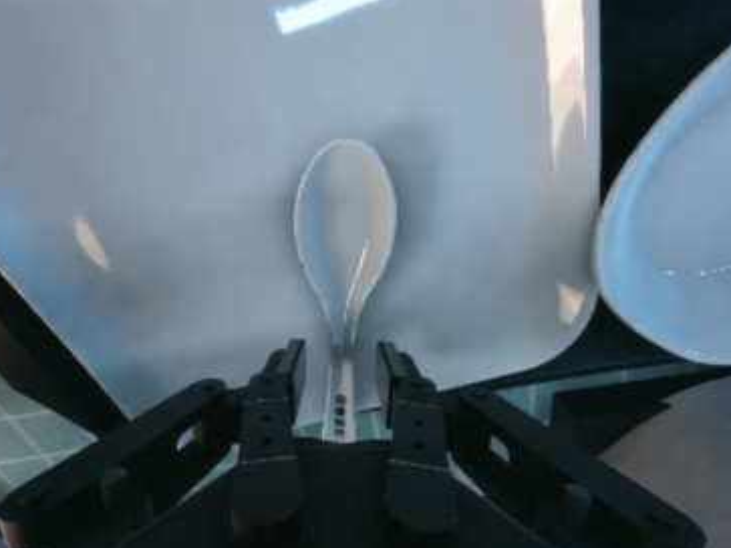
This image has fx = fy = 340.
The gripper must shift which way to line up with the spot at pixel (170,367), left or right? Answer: left
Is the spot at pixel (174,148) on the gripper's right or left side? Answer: left
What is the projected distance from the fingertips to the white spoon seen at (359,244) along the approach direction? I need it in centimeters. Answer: 1.2
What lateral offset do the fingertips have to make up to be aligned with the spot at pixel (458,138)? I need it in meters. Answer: right 0.044
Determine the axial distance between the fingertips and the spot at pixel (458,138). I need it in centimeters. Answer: 0.5
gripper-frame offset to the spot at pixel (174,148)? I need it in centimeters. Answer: left 6.7, up 9.0 and forward 0.6
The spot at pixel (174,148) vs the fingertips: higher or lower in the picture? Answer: higher
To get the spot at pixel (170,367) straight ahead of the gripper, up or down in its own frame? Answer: down
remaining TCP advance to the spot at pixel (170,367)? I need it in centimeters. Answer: 2.6
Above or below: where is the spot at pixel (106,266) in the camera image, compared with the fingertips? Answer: above
